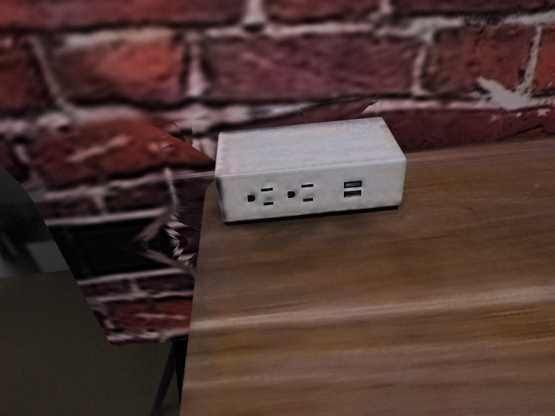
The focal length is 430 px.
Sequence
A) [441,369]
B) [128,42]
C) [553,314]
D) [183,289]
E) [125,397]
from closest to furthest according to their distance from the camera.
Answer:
[441,369], [553,314], [128,42], [183,289], [125,397]

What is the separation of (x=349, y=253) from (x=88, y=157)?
0.243 m

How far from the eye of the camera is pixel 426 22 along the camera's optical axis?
340mm

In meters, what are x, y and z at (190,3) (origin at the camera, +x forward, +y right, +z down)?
(0.323, -0.065, -0.153)

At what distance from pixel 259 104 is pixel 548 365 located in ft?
0.881

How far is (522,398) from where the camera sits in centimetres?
21.9

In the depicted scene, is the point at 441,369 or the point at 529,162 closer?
the point at 441,369

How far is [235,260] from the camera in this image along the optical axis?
0.309 m

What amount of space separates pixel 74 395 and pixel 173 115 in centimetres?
109.9

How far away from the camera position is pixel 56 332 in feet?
4.380

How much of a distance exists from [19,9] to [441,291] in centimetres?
34.2

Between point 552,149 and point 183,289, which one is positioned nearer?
point 552,149

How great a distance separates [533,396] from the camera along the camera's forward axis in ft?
0.719

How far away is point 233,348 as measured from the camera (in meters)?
0.253

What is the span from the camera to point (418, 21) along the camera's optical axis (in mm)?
340

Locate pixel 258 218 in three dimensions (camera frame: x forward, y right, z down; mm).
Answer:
(333, -15, 8)

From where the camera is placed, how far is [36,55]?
317 millimetres
